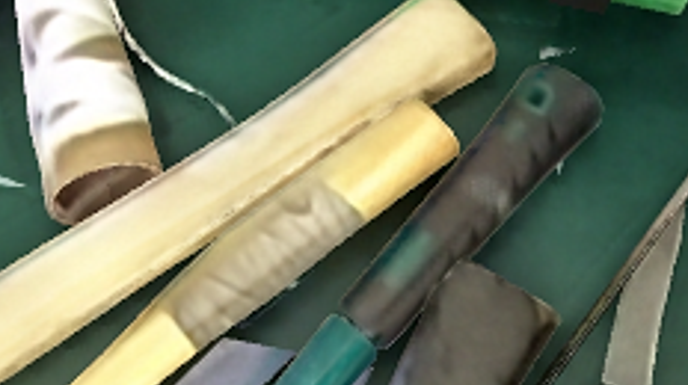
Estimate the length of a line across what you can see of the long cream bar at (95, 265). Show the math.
Real span ≈ 3.4 cm
Edges: (70, 228), (119, 301)
Span in the image = √((119 − 70)² + (301 − 228)²) = 88 px
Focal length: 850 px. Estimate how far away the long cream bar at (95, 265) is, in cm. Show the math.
Distance from the camera = focal length × real span ÷ span in the image = 850 × 3.4 ÷ 88 = 32.8 cm
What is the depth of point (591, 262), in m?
0.34
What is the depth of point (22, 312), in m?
0.31
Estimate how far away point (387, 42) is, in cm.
36.2
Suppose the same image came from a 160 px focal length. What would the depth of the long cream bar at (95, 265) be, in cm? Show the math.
Distance from the camera = focal length × real span ÷ span in the image = 160 × 3.4 ÷ 88 = 6.2 cm
